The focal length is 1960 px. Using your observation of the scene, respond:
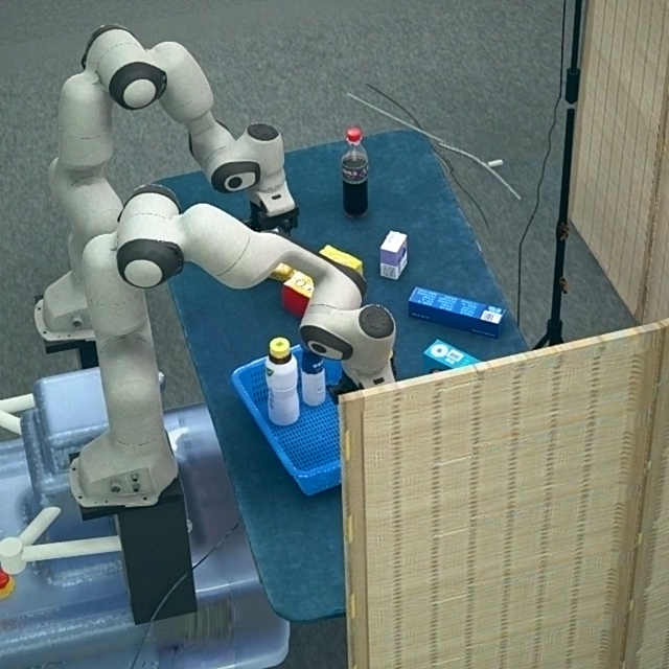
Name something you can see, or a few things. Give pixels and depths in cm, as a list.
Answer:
- long blue box [439, 309]: 432.4 cm
- white bottle [281, 396]: 407.7 cm

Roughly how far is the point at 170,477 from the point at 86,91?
80.3 centimetres

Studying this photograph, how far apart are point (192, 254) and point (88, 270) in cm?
20.6

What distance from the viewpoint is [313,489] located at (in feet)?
13.07

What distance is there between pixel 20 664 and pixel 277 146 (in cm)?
125.8

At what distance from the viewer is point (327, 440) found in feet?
13.49

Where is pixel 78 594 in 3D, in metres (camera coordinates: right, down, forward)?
(-0.571, 0.580, 4.365)

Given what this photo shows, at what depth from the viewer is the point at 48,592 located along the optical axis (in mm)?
4371

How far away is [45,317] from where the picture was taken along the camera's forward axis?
14.227ft

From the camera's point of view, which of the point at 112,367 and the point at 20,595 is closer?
the point at 112,367

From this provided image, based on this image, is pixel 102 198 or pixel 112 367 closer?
pixel 112 367

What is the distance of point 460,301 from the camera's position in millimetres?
4337

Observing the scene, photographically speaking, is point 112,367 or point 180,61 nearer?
point 112,367

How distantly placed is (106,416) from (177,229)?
0.76 m

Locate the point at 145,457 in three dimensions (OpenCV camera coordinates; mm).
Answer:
(-380, 247, 3935)

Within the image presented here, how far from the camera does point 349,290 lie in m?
3.73

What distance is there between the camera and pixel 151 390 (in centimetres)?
372.5

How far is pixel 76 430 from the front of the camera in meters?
4.15
